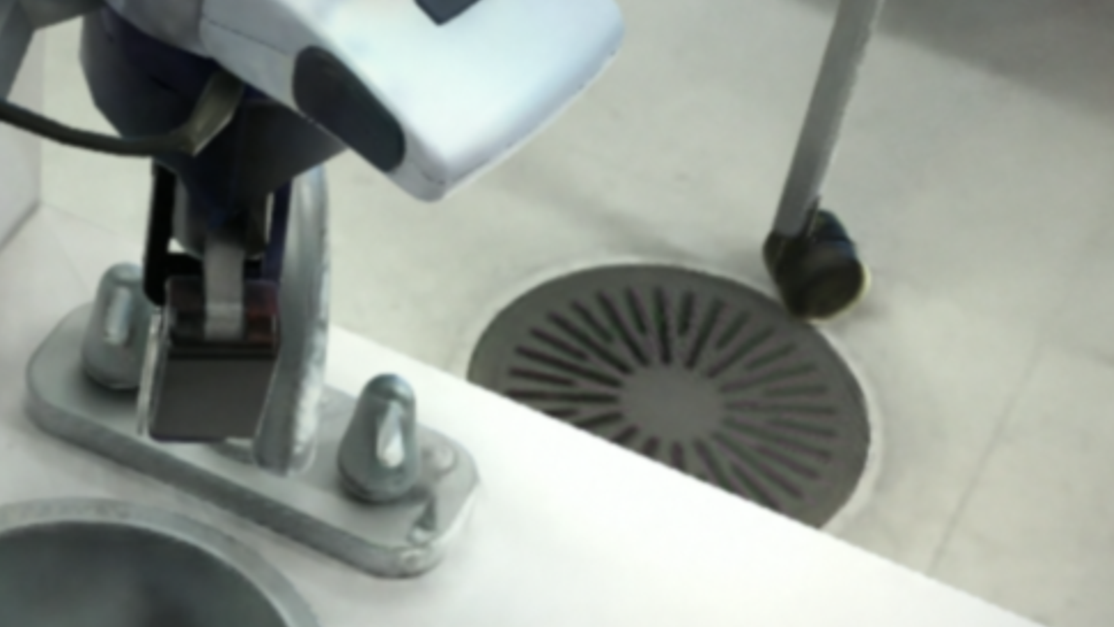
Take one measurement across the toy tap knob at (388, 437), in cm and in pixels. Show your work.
Actual span: about 2.5 cm
Endpoints: (342, 437), (418, 437)
Apparent span = 418 - 342 = 76 px
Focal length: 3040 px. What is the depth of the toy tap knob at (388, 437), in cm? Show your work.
Depth = focal length * actual span / apparent span = 3040 * 2.5 / 76 = 100.0 cm
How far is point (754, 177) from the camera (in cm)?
184.6
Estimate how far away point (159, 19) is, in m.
0.673
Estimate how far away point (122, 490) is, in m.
1.009
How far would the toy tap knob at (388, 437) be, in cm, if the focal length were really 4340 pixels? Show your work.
Depth = focal length * actual span / apparent span = 4340 * 2.5 / 76 = 142.8 cm
